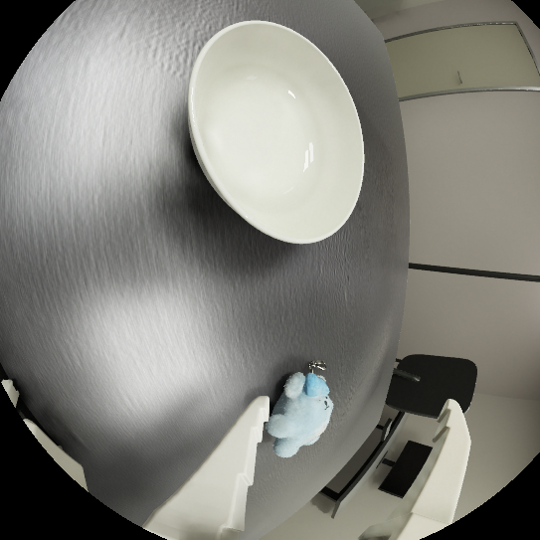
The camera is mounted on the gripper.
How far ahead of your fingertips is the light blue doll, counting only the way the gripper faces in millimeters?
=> 48
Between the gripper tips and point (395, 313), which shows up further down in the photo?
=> The gripper tips.
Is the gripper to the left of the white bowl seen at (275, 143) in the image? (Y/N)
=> N.
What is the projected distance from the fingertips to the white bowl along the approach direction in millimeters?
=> 104
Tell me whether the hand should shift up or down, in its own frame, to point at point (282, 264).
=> up
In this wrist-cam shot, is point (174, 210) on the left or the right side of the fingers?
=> left
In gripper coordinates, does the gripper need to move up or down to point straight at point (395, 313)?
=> down
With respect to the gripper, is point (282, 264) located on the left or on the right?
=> left
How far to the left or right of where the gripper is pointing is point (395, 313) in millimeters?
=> 214 to the right
